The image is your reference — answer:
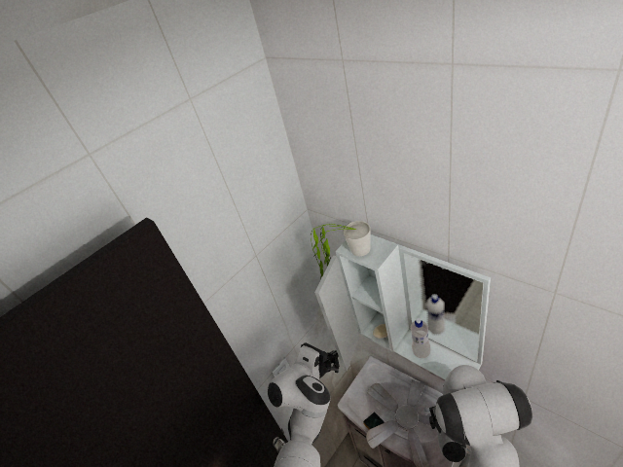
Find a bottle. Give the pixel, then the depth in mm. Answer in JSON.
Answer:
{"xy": [421, 340], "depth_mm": 1324}

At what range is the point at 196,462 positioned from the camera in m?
1.17

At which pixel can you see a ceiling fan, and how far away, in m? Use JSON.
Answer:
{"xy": [374, 439], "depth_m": 1.568}

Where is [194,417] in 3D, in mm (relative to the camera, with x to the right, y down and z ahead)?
(-331, 521, 1102)

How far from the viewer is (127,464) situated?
38.23 inches

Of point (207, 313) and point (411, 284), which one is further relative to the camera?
point (411, 284)

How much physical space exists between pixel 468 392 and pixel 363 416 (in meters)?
0.87

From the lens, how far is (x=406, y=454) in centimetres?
154.3

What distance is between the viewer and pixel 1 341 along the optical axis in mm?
677

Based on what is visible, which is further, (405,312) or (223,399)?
(405,312)

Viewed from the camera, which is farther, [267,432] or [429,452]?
[429,452]

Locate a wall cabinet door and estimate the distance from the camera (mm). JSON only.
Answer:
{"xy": [340, 314], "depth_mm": 1318}

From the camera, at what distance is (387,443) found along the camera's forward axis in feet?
5.22

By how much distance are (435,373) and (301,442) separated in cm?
61.9

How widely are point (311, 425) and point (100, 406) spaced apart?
55.8cm

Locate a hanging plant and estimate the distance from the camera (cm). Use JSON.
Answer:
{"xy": [356, 233], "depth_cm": 116.7}

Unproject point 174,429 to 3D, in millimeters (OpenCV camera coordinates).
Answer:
(-371, 532, 1058)

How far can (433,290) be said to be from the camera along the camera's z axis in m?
1.23

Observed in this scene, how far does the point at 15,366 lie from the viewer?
2.318 feet

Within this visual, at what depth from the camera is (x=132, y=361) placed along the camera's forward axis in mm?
892

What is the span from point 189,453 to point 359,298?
709mm
